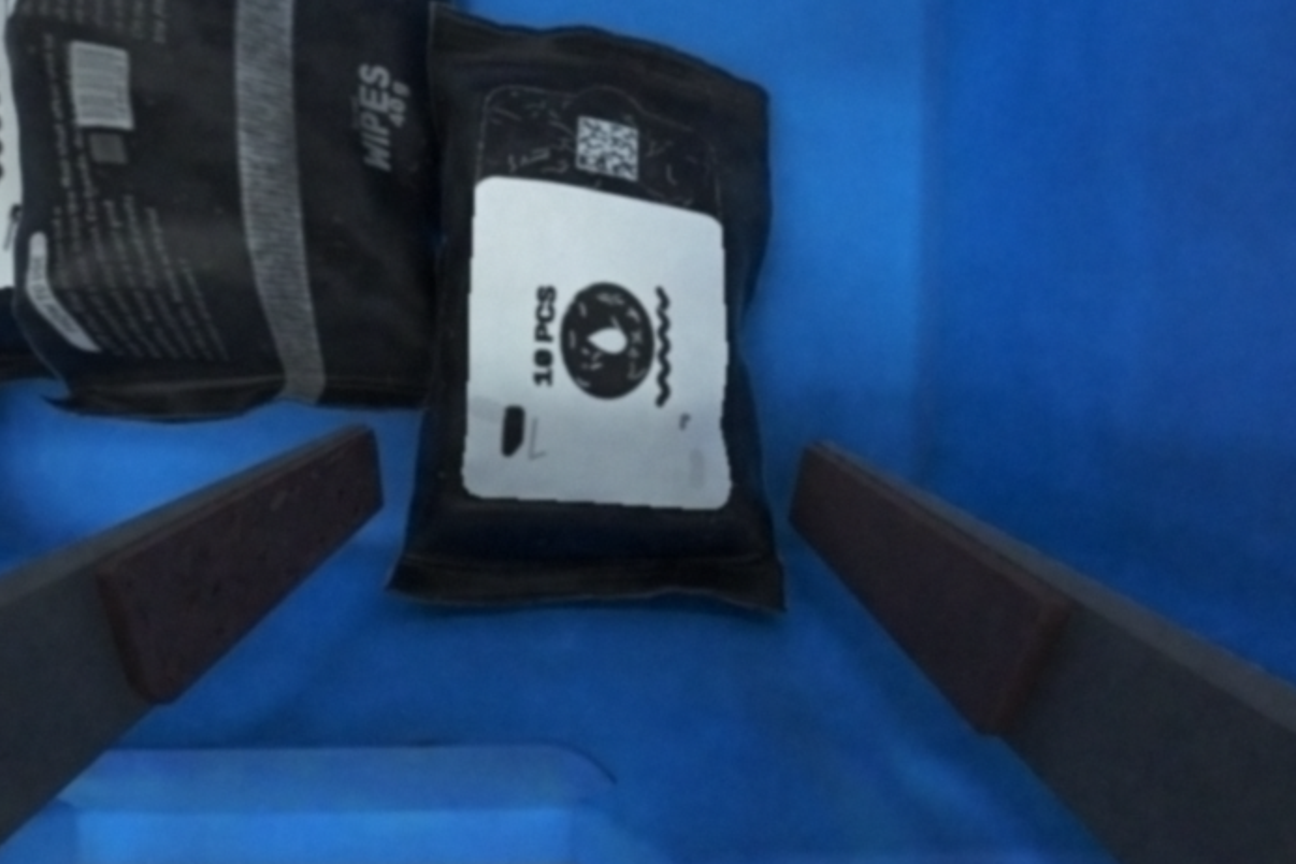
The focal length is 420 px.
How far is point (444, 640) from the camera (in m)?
0.09
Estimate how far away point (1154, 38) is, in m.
0.08
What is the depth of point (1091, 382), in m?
0.09
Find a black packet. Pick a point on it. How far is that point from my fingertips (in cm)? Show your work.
Where the fingertips would meet: pixel (589, 476), depth ~ 9.7 cm
Black packet: pixel (601, 326), depth ~ 8.6 cm
Forward = object depth - fingertip depth = 8.6 - 9.7 = -1.1 cm
Right of the fingertips ~ 0.3 cm
Down from the fingertips ~ -3.1 cm
Straight-line distance = sqrt(forward**2 + right**2 + down**2) = sqrt((-1.1)**2 + 0.3**2 + (-3.1)**2) = 3.3 cm
